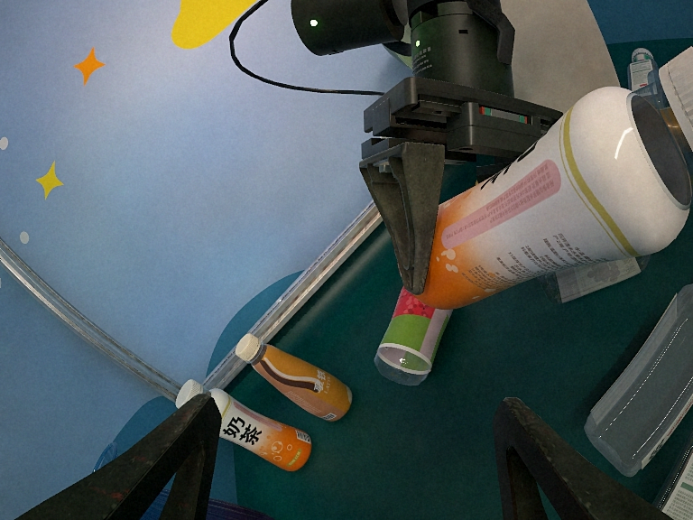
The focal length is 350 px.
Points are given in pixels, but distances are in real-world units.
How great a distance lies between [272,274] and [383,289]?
199mm

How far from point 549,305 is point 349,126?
425 mm

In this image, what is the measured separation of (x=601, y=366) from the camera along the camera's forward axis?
230 millimetres

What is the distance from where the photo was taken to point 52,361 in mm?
400

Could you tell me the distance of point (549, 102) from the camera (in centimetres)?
32.6

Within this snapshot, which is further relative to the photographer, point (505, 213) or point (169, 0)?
point (169, 0)

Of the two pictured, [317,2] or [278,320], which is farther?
[278,320]

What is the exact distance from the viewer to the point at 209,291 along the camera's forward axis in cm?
57.3

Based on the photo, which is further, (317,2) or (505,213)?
(317,2)

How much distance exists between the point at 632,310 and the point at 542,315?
95 millimetres

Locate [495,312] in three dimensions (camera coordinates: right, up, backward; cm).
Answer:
(16.7, -5.9, -36.0)

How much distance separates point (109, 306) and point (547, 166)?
661mm

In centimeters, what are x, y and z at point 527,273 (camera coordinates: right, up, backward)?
(7.2, -0.5, -12.5)

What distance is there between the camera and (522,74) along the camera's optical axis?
12.19 inches

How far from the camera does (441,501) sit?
252 mm

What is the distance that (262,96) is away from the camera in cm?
50.7

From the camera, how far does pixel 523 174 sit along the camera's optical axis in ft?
0.335
